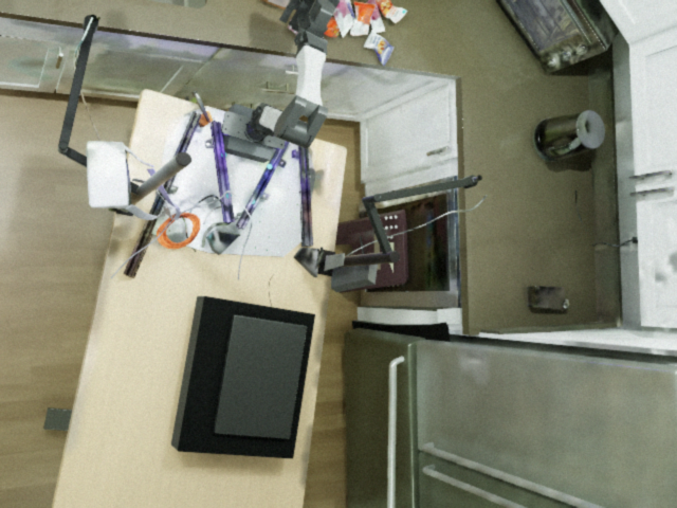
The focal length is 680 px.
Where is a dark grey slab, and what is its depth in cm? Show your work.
Position in the image: (241, 405)
Edge pixels: (251, 435), (269, 319)
Size in the image = √((269 − 251)² + (435 − 319)²) = 117 px
Real size ≈ 34.0 cm
Distance from the camera = focal length × real size ÷ size in the image = 680 × 34.0 ÷ 117 = 197.6 cm
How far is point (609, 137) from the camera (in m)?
2.658
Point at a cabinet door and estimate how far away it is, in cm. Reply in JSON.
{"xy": [402, 146], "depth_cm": 286.7}
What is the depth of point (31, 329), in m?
2.621
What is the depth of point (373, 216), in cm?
185.7
